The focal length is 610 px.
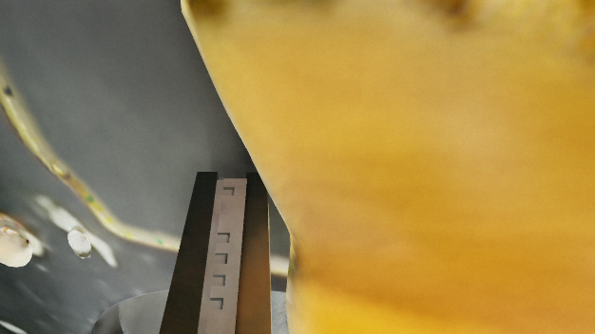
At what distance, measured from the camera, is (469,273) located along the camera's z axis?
7.7 cm

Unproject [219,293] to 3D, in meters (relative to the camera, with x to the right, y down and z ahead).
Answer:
(-0.011, 0.018, 0.088)

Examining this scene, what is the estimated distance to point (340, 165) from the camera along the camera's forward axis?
0.226ft

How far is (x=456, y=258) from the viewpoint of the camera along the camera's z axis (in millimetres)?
75

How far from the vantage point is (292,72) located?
65 millimetres

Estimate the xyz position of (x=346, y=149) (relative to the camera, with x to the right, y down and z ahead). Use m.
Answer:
(0.005, -0.002, 0.067)

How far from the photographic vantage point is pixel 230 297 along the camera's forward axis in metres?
0.088

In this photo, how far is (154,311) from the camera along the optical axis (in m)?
0.255

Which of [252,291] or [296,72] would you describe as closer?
[296,72]

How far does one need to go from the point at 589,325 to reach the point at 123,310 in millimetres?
184

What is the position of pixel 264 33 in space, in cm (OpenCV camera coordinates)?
(-0.3, -1.4, 6.4)

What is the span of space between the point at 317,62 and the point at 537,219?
0.029 m

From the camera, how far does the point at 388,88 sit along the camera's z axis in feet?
0.201

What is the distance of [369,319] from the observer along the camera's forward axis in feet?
0.317

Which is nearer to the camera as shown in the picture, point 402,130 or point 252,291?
point 402,130

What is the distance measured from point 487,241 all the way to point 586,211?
0.012 metres

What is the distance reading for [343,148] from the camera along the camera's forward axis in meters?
0.067

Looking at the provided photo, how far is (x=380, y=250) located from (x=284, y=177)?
0.64 inches

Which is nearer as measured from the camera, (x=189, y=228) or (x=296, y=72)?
(x=296, y=72)

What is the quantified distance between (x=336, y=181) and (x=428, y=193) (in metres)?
0.011
